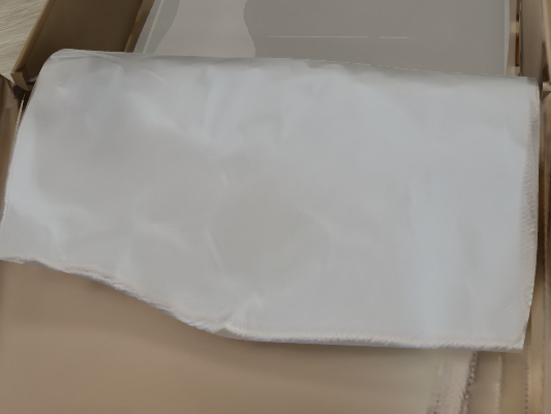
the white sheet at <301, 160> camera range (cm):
46.2
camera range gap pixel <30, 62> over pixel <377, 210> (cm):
8.7
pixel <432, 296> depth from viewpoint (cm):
41.9
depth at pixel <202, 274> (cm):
45.1
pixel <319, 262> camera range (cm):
43.9
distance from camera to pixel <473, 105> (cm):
45.7
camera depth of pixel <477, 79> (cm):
46.8
